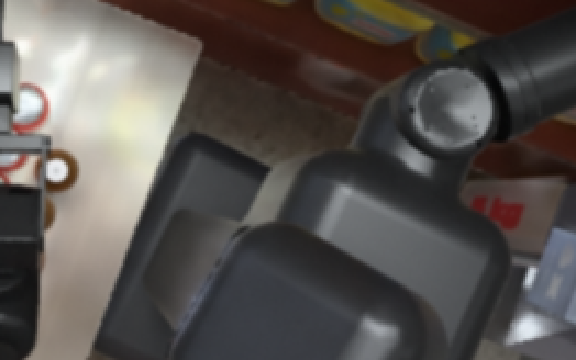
depth of pixel column 434, row 137
Measure in m.
Answer: The camera is separated from pixel column 434, row 137 by 0.663 metres.
Tell me the distance from the viewpoint to pixel column 421, row 25. Measure in m.
Answer: In camera coordinates, pixel column 421, row 25 has a depth of 1.184 metres.
depth of pixel column 337, row 295
Measure in m.
Answer: From the lens, pixel column 337, row 295 is about 0.501 metres away.
Estimate the distance from the camera to pixel column 370, row 205. Measure in m.
Answer: The camera sees pixel column 370, row 205 at a depth of 0.645 metres.
Please tell me the depth of pixel column 185, row 290 as seen from the camera. Measure in m.
Answer: By my estimate, pixel column 185, row 290 is 1.118 metres from the camera.
Less than 0.7 metres between the lens and pixel column 194, row 253? Return a boolean.
Answer: false
What's the depth of pixel column 491, row 128 in this frame in m?
Answer: The image puts pixel column 491, row 128 at a depth of 0.677 metres.
